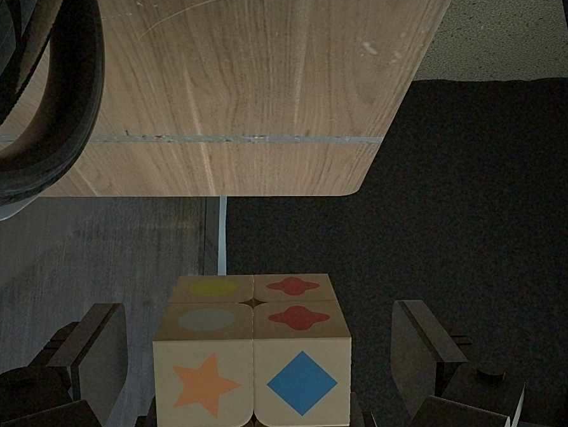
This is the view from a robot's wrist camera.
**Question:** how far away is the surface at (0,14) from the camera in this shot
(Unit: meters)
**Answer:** About 0.19 m from the camera.

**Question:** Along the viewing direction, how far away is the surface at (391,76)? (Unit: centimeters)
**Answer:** I'd say 54 cm.

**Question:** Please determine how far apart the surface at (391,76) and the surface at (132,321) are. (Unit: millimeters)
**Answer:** Close to 1617 mm.

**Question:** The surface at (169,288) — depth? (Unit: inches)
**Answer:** Its depth is about 78 in.

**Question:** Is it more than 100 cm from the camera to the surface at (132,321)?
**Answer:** Yes.

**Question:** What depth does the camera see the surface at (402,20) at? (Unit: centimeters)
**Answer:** It's about 46 cm away.

